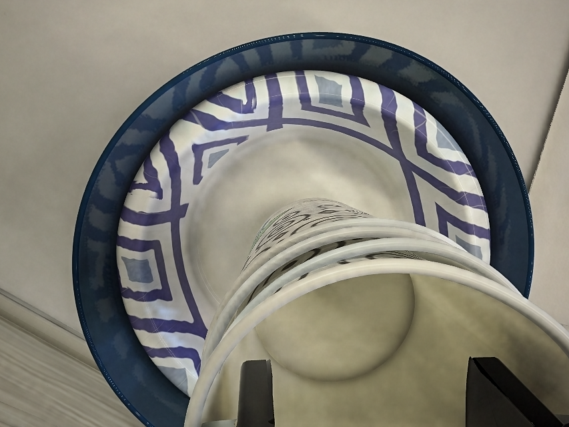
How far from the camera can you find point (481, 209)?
0.251 meters

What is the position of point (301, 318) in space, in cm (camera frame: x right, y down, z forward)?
(0.6, 3.9, 23.1)

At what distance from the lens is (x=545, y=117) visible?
1.003 feet

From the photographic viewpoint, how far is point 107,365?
23.8 centimetres

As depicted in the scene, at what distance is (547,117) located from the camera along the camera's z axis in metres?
0.306

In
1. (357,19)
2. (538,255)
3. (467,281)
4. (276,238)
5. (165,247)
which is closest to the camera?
(467,281)

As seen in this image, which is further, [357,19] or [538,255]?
[538,255]

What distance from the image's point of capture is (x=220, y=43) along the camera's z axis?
0.282m

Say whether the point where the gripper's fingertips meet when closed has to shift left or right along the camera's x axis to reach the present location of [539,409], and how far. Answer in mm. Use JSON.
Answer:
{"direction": "right", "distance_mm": 32}

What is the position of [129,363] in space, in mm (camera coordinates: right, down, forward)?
(-62, 60, 249)

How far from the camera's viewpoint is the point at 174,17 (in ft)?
0.909

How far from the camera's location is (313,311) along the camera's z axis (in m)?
0.231

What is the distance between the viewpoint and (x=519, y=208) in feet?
0.800

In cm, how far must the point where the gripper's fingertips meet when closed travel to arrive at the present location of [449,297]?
4.6

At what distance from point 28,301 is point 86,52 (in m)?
0.120

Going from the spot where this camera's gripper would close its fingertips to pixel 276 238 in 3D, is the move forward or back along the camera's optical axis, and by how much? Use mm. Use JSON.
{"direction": "forward", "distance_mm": 33}

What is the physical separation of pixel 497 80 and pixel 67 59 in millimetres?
198

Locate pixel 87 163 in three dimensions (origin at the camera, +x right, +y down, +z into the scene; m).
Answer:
(-0.090, -0.023, 0.286)

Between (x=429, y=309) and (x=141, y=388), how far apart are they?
4.61 inches

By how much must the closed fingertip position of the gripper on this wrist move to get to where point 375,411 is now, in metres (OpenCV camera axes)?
(0.010, 0.022, 0.050)

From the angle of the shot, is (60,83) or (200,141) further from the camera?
(60,83)

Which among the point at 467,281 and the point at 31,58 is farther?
the point at 31,58

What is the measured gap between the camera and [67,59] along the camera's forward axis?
0.275 metres

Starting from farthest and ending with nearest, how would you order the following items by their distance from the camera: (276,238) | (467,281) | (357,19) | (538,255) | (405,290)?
1. (538,255)
2. (357,19)
3. (405,290)
4. (276,238)
5. (467,281)

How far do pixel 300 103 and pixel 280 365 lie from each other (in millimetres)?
99

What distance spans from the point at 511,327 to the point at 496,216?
0.109 m

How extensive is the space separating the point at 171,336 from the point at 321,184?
9.2cm
